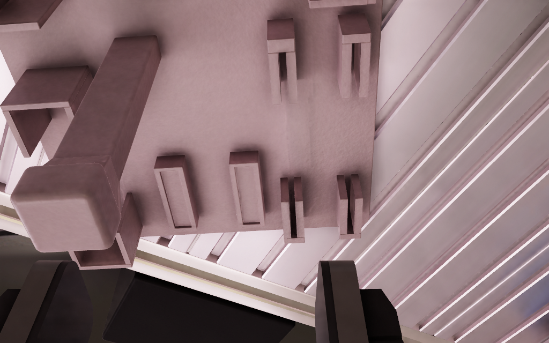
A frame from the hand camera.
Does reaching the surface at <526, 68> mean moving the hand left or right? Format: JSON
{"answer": "right"}

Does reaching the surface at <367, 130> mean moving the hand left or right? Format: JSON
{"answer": "right"}

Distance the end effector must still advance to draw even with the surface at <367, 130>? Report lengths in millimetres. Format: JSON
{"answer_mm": 202}

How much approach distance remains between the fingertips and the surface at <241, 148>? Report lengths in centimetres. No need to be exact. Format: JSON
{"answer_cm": 20}

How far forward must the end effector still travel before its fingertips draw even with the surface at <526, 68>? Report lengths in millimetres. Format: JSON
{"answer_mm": 208}

